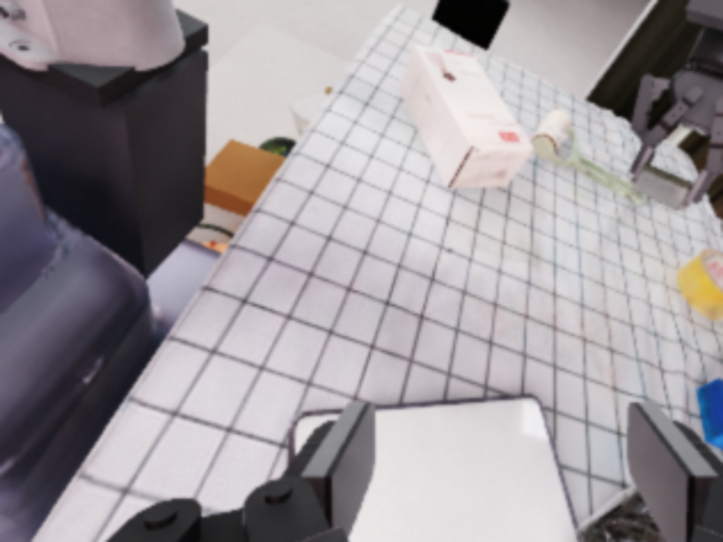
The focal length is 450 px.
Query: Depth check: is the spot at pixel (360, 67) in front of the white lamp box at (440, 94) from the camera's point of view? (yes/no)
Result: no
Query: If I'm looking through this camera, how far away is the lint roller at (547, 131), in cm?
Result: 61.9
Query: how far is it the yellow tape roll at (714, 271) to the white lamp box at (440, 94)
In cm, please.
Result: 48.8
